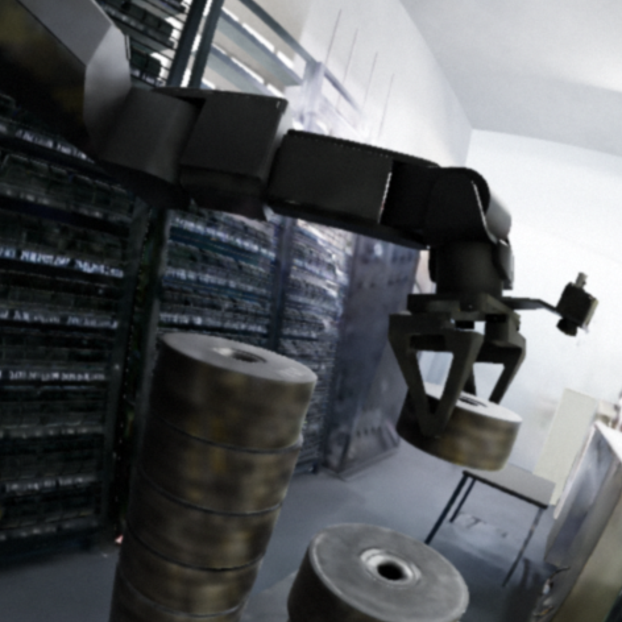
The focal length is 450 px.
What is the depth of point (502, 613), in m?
1.338
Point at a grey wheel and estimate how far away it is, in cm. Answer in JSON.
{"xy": [485, 432], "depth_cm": 27.9}
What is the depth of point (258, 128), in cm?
35.9
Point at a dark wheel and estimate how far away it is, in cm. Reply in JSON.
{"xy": [187, 481], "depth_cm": 23.0}
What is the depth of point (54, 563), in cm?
112.3
